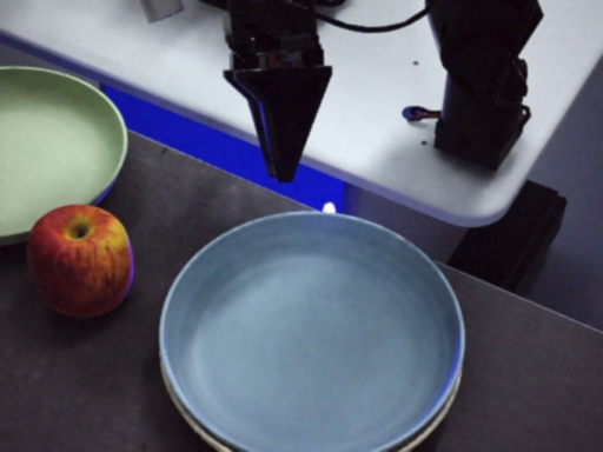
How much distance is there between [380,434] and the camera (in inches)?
29.49

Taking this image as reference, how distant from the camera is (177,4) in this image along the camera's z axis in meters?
0.748

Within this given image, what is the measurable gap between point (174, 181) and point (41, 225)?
0.152 m

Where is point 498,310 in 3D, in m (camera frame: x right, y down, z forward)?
(0.139, 0.059, 0.843)

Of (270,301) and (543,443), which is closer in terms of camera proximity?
(543,443)

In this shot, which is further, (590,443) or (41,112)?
(41,112)

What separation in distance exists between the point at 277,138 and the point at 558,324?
0.237m

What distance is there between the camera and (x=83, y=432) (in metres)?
0.759

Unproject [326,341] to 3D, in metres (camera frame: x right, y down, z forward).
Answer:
(0.017, 0.077, 0.796)

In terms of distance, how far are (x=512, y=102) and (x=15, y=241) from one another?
38.2cm

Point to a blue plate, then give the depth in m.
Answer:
[295, 334], 0.799 m

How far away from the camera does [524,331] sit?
830 millimetres

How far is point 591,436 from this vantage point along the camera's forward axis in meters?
0.770

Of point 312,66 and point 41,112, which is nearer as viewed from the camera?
point 312,66

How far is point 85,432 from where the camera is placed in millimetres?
759

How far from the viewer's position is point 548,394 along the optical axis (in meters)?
0.792

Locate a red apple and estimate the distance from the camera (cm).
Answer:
[91, 264], 78.3 cm

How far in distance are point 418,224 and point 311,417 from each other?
2.396 feet

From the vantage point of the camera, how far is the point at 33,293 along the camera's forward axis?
84.0 centimetres
